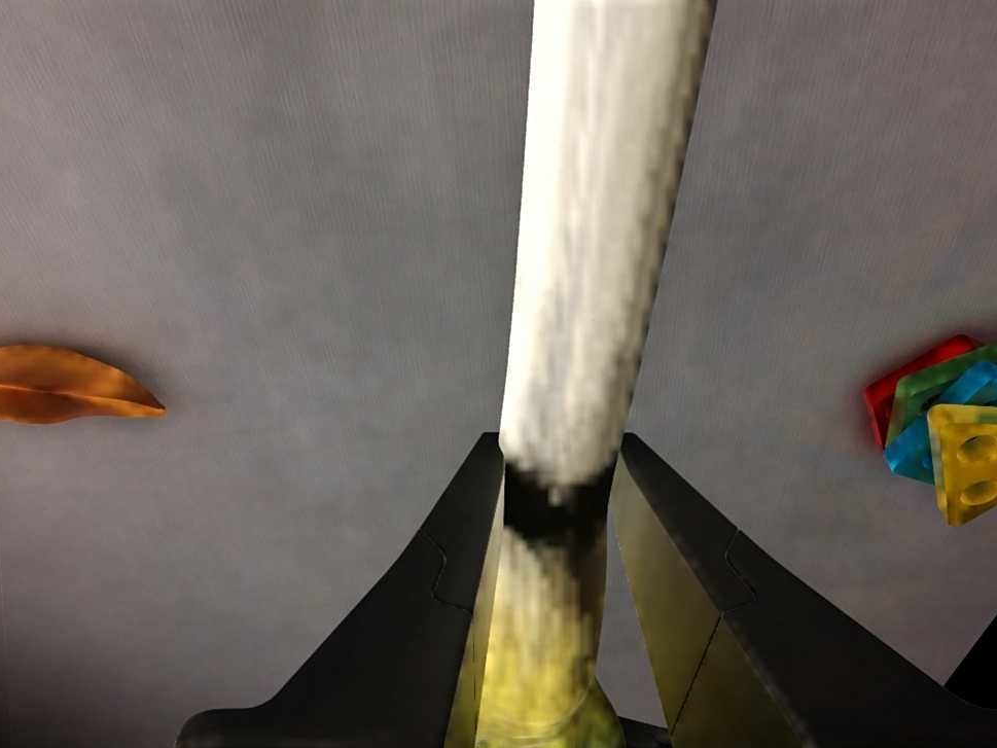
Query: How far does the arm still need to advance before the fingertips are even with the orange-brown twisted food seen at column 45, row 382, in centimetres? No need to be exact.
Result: Approximately 6 centimetres.
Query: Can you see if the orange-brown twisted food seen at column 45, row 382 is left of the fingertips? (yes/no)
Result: Yes.
